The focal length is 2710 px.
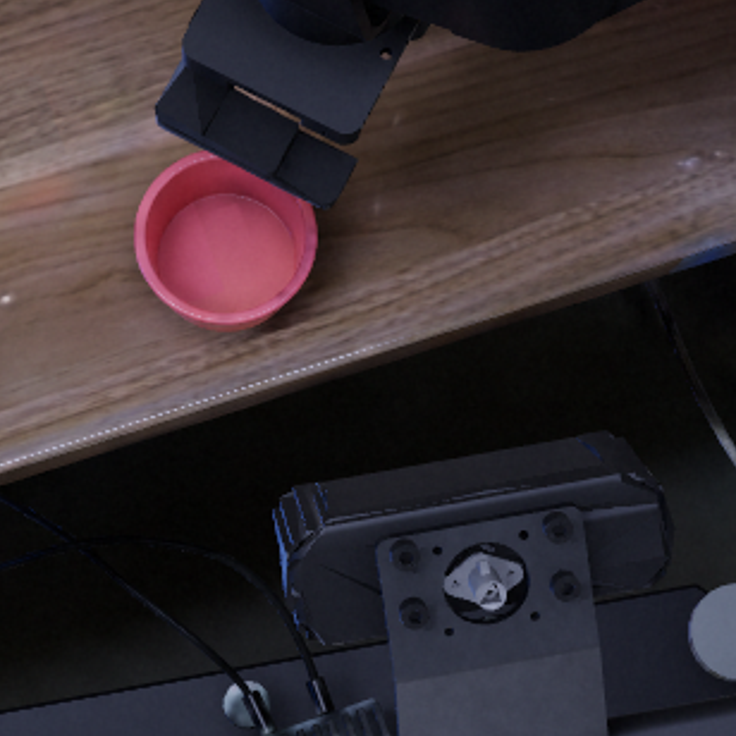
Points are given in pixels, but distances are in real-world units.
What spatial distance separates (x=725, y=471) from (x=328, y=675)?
16.60 inches

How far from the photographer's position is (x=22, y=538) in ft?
6.26

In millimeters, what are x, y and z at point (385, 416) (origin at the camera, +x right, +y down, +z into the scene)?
(13, 35, 1940)

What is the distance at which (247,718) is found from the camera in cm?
158.1

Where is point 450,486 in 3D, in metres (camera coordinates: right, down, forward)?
(0.020, 0.029, 0.661)

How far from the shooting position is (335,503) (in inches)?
26.07

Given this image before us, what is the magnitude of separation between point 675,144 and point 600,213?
0.137 feet

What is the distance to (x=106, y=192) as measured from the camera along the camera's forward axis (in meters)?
1.07

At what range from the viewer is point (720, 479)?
6.369ft

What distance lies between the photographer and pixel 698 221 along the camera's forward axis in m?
1.08

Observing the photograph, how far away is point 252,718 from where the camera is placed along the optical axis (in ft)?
5.12

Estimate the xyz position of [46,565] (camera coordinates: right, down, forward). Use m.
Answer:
(-0.226, 0.139, 1.905)

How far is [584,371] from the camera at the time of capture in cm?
195.4

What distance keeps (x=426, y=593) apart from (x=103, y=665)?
1265mm

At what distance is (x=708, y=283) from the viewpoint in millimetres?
1973
